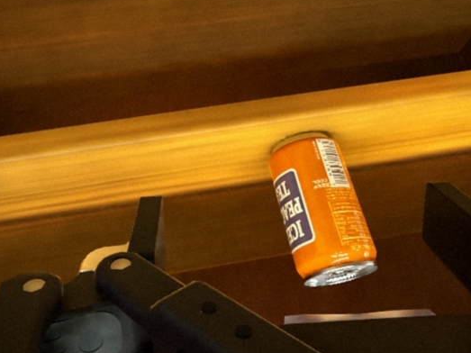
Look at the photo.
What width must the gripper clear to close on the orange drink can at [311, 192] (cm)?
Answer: Maybe 5.6cm.
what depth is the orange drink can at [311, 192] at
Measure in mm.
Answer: Approximately 346mm.
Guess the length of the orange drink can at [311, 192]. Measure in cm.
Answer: Approximately 11.6cm.
